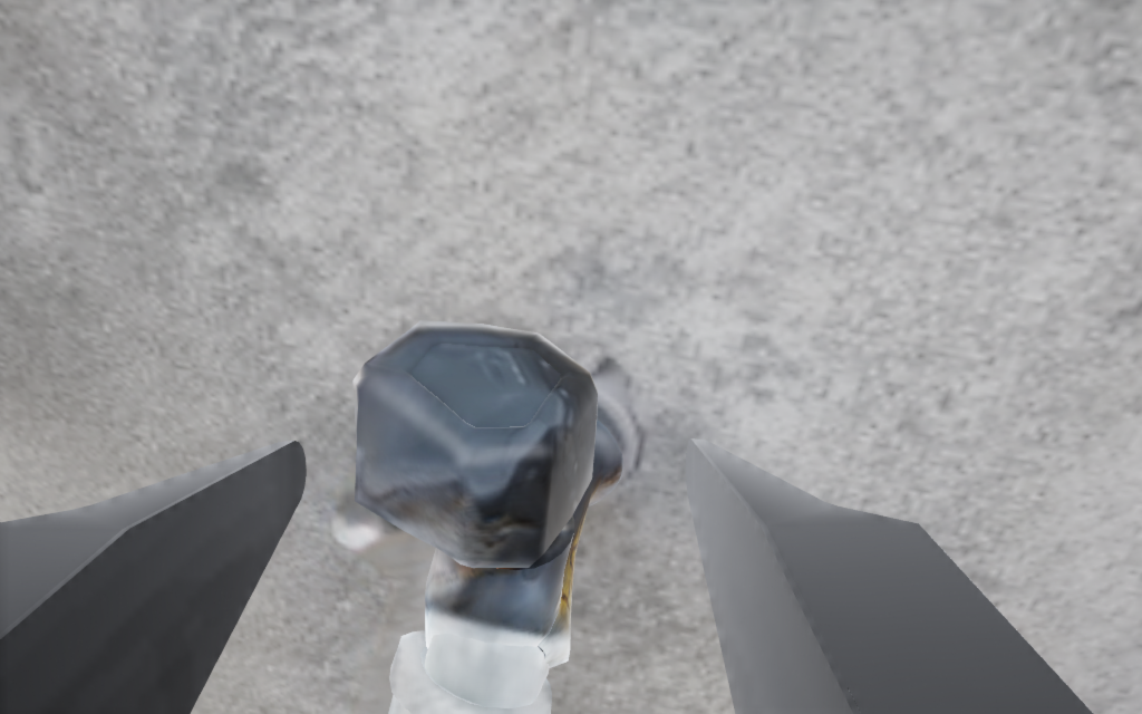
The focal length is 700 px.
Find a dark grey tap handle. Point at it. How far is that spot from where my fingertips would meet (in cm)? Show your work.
Where the fingertips would meet: at (497, 458), depth ~ 9.0 cm
Dark grey tap handle: at (490, 452), depth ~ 7.4 cm
Forward = object depth - fingertip depth = 7.4 - 9.0 = -1.6 cm
Right of the fingertips ~ 0.1 cm
Down from the fingertips ~ -0.3 cm
Distance = sqrt(forward**2 + right**2 + down**2) = sqrt((-1.6)**2 + 0.1**2 + (-0.3)**2) = 1.6 cm
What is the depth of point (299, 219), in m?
0.139
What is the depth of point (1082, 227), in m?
0.116
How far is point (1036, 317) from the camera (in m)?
0.124
